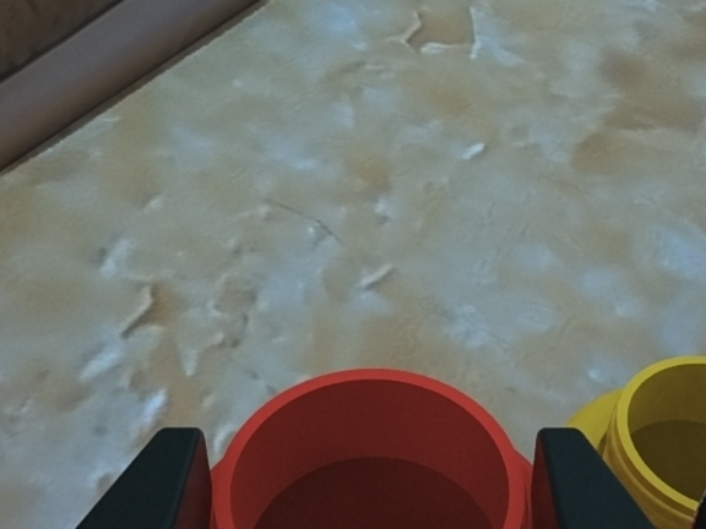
The camera is separated from pixel (698, 85) by 463 mm.
From the look of it, pixel (272, 33) is 481 mm from the camera.
From where the picture was taken, pixel (193, 153) is about 415 mm away.
Depth comparison of pixel (445, 50) and pixel (695, 470): the farther is pixel (445, 50).
The depth of pixel (281, 56) is 468 mm.
In this image, the depth of pixel (244, 74) is roughly 457 mm.
